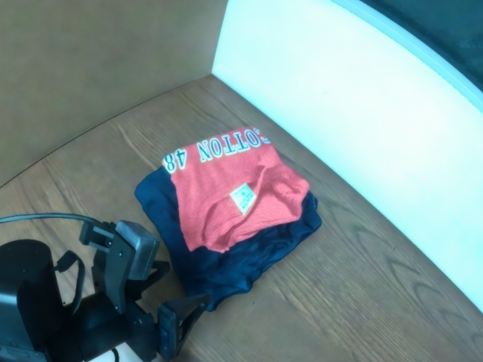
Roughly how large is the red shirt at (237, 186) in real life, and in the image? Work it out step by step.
Real size ≈ 18.8 cm
Edge pixels: (178, 208), (291, 168)
Size in the image = √((291 − 178)² + (208 − 168)²) = 120 px
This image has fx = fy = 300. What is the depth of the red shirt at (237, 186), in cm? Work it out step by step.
Distance from the camera = focal length × real size ÷ size in the image = 300 × 18.8 ÷ 120 = 47.0 cm
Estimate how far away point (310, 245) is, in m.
0.621
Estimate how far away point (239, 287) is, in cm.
48.5
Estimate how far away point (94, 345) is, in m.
0.210
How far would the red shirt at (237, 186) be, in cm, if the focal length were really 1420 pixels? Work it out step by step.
Distance from the camera = focal length × real size ÷ size in the image = 1420 × 18.8 ÷ 120 = 222.5 cm
